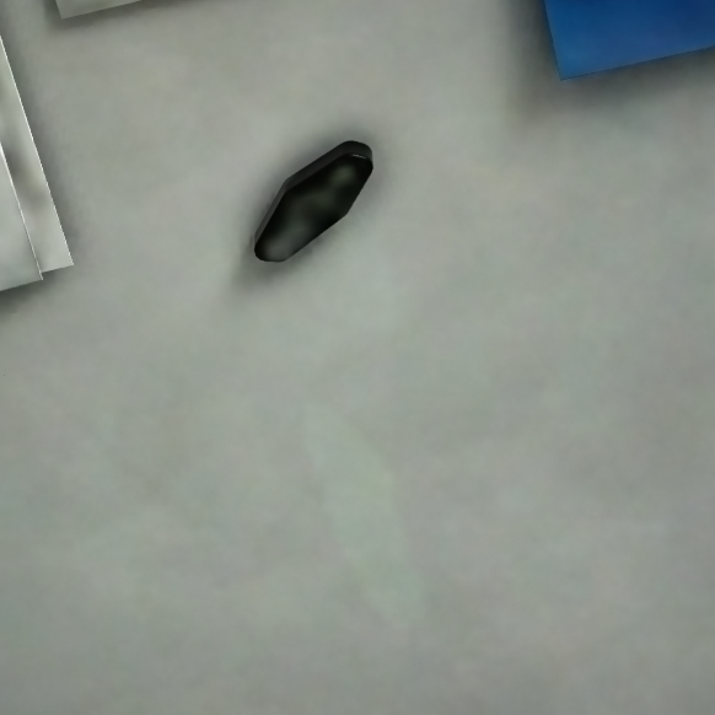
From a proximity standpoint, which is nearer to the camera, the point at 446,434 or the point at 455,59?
the point at 455,59

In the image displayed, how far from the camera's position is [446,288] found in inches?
26.10

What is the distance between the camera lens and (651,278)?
26.09 inches

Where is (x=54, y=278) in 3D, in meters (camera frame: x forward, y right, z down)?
(0.660, -0.071, -0.019)

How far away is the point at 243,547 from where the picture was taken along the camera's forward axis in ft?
2.30

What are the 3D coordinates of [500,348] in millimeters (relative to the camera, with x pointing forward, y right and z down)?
(672, 34, -2)

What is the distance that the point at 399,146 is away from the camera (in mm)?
643

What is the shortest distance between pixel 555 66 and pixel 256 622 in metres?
0.17

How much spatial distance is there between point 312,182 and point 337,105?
18 millimetres

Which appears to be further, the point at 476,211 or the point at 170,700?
the point at 170,700

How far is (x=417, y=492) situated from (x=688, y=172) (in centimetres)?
10.8

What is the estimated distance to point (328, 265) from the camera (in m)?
0.66

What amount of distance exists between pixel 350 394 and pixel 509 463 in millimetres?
44

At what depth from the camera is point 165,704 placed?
2.383 feet

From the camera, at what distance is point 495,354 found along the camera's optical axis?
0.67 m

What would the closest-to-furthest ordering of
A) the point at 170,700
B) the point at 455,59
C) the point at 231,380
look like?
the point at 455,59 < the point at 231,380 < the point at 170,700

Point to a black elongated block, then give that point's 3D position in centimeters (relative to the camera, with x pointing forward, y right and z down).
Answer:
(300,193), at (63.9, -1.3, -3.7)

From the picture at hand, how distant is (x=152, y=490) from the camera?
2.269 ft
